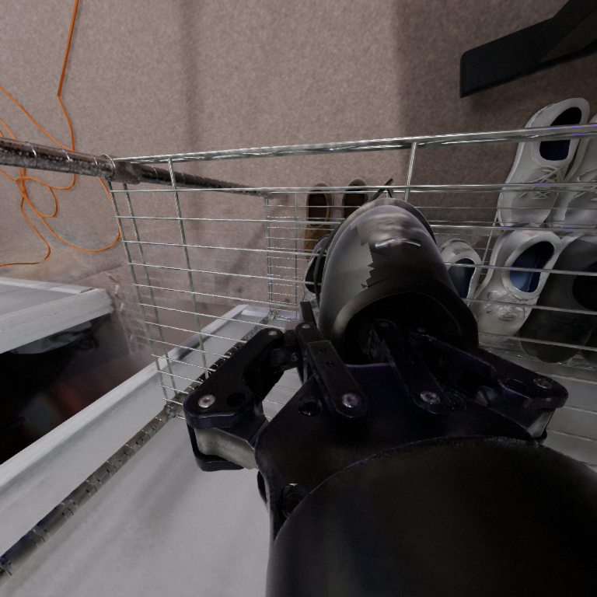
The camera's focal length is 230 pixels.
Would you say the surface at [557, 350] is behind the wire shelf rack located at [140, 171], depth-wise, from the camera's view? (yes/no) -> yes
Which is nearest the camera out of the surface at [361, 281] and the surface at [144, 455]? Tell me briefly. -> The surface at [361, 281] is closer.
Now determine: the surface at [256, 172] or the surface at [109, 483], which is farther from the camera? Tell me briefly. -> The surface at [256, 172], it's more distant.
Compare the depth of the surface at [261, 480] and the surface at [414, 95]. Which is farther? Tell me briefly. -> The more distant is the surface at [414, 95].
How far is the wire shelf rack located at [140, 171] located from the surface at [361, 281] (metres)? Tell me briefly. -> Just about 0.327 metres.
